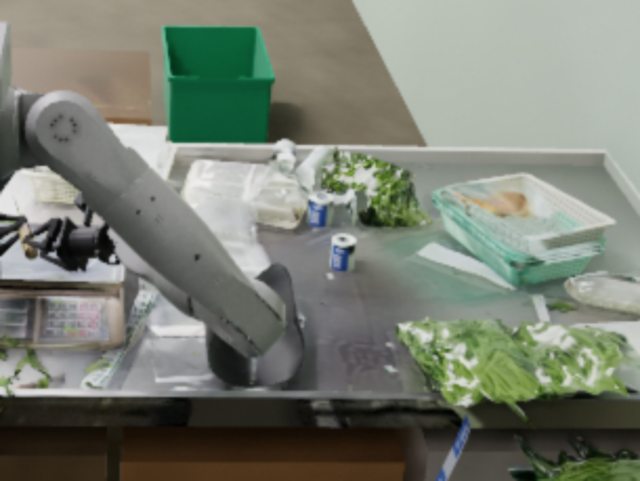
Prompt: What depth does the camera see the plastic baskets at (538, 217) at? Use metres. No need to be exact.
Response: approximately 3.4 m

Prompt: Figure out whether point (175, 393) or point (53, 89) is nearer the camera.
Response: point (175, 393)

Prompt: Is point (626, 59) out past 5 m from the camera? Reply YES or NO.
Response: NO

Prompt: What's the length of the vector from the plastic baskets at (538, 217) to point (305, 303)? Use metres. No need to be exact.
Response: approximately 0.7 m

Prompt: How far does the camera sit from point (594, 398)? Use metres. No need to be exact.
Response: approximately 2.8 m

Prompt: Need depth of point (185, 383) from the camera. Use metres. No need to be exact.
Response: approximately 2.8 m

